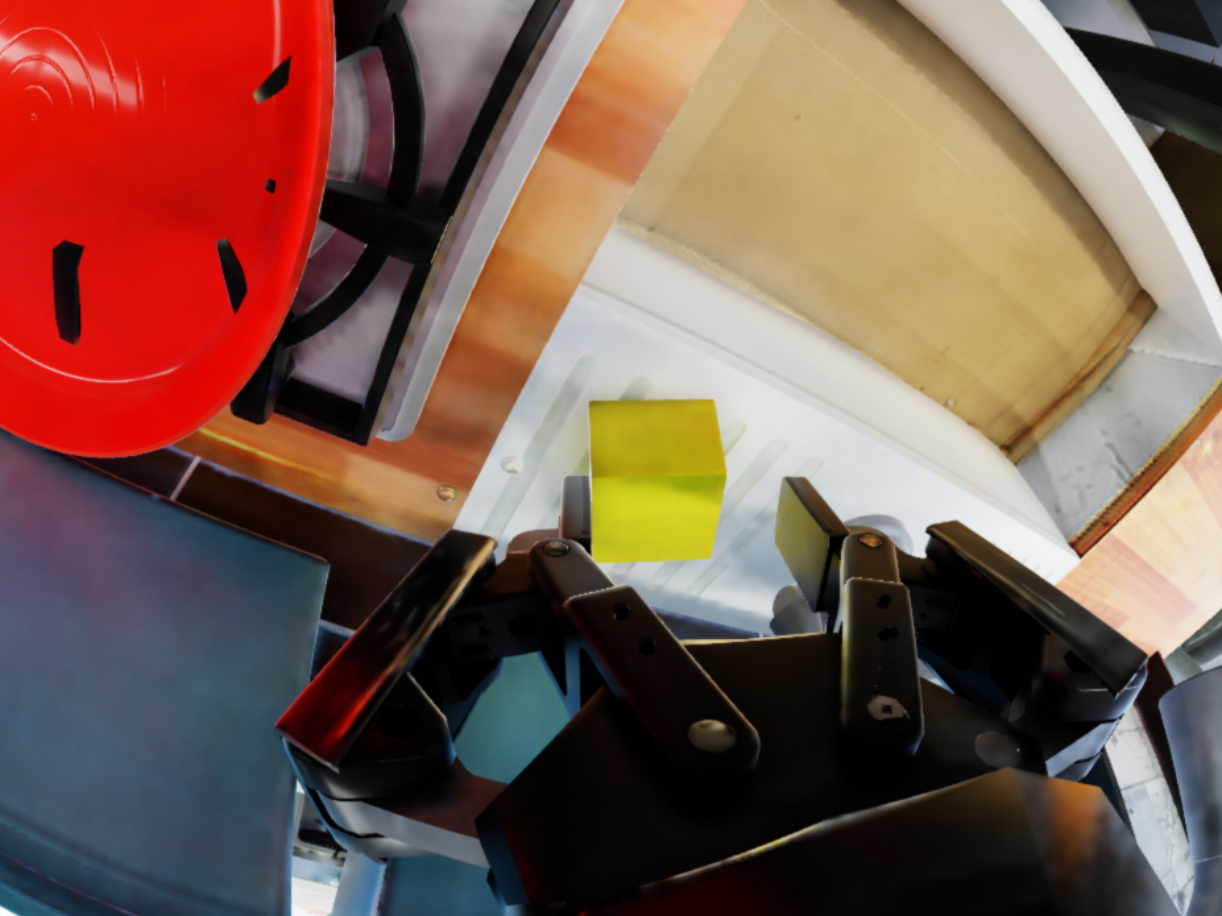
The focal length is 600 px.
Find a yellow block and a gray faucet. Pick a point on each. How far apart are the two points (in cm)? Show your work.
Yellow block: at (658, 452), depth ~ 17.8 cm
Gray faucet: at (1205, 720), depth ~ 10.0 cm
Offset across the image ~ 17.9 cm
Depth offset = 17.8 - 10.0 = 7.8 cm
Total distance = sqrt(offset across the image**2 + depth offset**2) = sqrt(17.9**2 + 7.8**2) = 19.5 cm
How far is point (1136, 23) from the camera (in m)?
0.473
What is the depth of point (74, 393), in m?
0.128
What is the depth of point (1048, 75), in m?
0.138
